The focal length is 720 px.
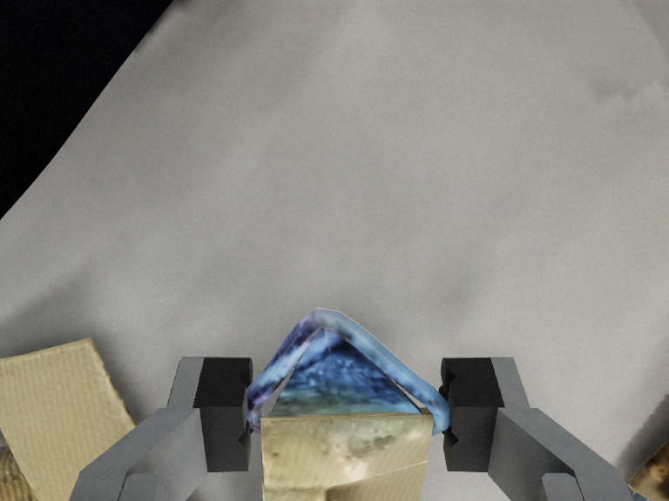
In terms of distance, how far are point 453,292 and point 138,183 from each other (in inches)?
2.96

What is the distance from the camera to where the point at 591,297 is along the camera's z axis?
0.164 meters

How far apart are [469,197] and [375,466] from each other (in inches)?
2.39

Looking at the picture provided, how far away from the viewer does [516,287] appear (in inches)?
6.46

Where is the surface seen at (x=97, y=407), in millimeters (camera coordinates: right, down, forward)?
(-55, 37, 168)

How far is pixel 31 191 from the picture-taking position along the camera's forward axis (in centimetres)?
16.2

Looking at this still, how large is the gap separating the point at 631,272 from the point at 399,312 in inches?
2.07

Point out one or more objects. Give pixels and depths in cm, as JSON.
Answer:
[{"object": "tan strap", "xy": [306, 447], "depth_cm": 14.6}]

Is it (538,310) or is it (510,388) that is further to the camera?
(538,310)

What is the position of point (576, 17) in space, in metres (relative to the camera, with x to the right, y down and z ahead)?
(0.047, -0.045, 0.141)

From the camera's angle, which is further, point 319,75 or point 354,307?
point 354,307

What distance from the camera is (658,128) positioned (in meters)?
0.148

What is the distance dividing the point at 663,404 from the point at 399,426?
7.4 cm

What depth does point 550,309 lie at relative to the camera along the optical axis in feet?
0.544

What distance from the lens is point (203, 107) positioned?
0.152 metres

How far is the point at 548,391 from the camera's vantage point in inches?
6.87

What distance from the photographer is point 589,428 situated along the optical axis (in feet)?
0.583
